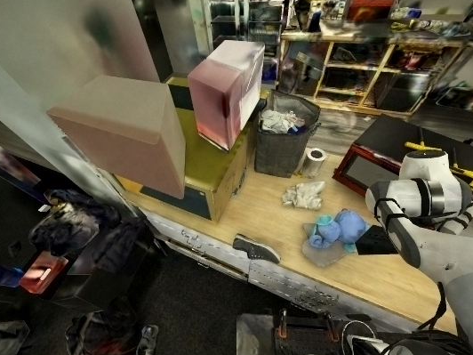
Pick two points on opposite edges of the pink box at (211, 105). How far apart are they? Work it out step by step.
Physical span ≈ 20.8 cm
Opposite edges: (193, 105), (240, 106)
Span in the image = √((240 - 193)² + (106 - 105)²) = 47 px
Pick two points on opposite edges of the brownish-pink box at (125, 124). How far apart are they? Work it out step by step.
Physical span ≈ 40.8 cm
Opposite edges: (108, 171), (142, 80)
Span in the image = √((142 - 108)² + (171 - 80)²) = 97 px
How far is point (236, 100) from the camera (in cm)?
77.2
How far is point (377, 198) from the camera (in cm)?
47.9
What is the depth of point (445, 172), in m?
0.44
